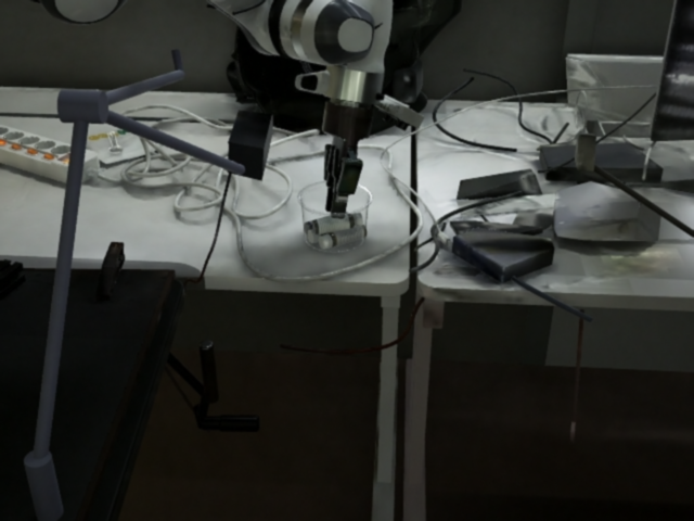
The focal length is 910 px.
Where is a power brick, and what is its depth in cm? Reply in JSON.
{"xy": [521, 259], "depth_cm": 135.9}
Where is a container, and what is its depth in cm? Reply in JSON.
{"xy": [335, 230], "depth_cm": 140.7}
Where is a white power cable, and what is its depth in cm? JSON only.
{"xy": [235, 215], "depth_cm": 151.0}
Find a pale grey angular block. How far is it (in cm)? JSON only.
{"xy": [589, 218], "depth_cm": 148.5}
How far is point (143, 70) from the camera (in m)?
2.017
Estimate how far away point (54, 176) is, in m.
1.636
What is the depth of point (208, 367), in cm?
124.8
